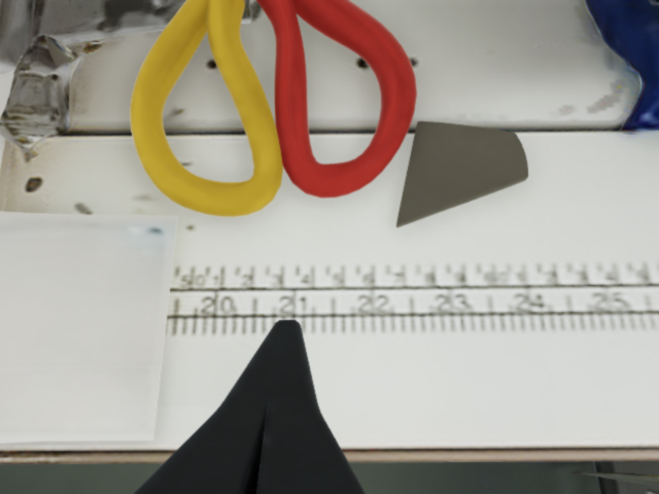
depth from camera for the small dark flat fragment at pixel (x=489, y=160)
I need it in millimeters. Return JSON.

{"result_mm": 198}

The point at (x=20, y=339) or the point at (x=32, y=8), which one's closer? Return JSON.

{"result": "point at (x=20, y=339)"}

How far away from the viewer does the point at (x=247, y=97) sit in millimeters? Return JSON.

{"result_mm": 201}

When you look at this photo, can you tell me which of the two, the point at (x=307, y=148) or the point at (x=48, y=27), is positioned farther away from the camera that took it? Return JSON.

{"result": "point at (x=48, y=27)"}

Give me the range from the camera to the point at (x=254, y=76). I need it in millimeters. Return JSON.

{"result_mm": 205}

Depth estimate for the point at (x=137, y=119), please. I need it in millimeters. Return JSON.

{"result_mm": 199}

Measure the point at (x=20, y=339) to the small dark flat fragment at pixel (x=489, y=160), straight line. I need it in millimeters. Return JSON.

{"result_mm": 164}

